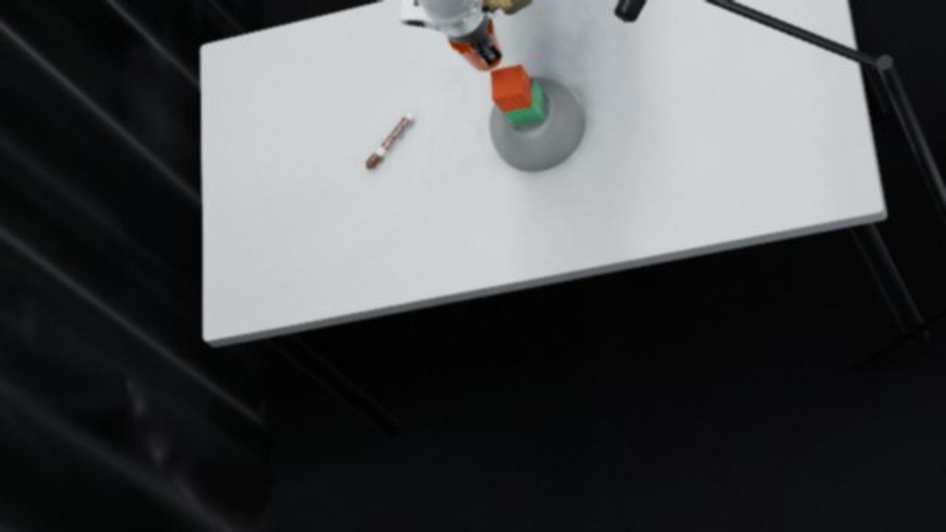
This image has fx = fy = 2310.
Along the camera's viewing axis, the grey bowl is 13ft out.
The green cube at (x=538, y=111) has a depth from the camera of 13ft.
